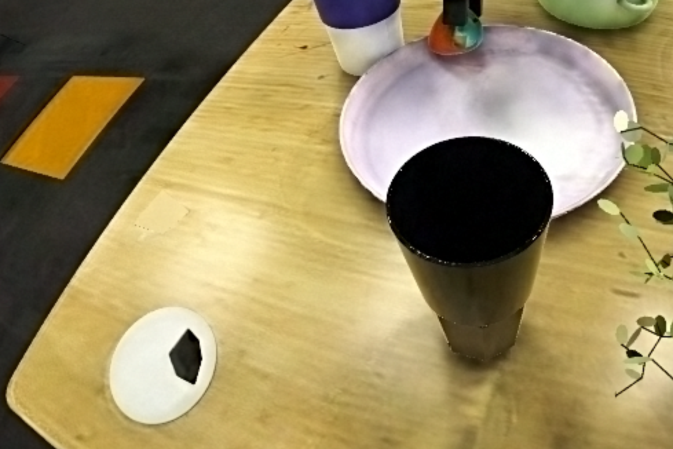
What is the depth value of the toy strawberry @ (456, 37)?
A. 28.7 cm
B. 70.9 cm
C. 45.1 cm
D. 111.4 cm
C

Quick one: depth of the black cup @ (483, 227)?
A. 29.1 cm
B. 57.8 cm
C. 114.8 cm
A

For my lab report, what is the width of the black cup @ (483, 227)?
A. 6.8 cm
B. 10.5 cm
A

How far is the toy strawberry @ (456, 37) from the black cup @ (483, 227)?
A. 14.4 cm
B. 5.7 cm
C. 22.9 cm
D. 9.1 cm
C

